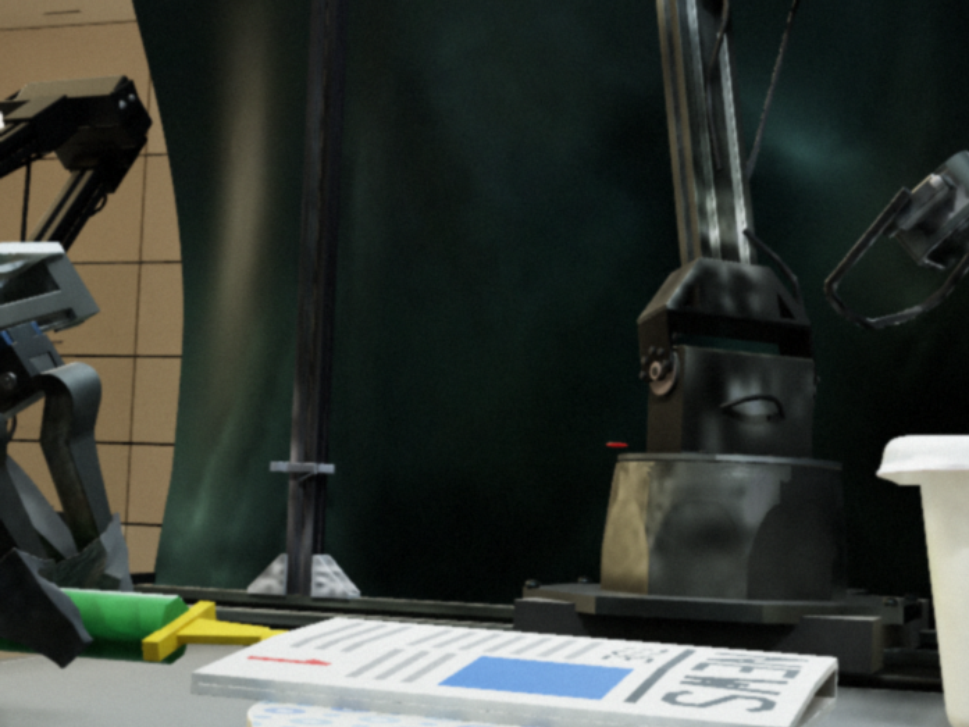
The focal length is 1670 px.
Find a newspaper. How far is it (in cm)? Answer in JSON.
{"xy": [570, 690], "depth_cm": 37.9}
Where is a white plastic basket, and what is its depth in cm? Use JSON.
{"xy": [955, 506], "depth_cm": 62.6}
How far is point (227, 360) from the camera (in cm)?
124.3
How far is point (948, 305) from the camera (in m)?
1.06
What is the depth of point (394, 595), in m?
1.13
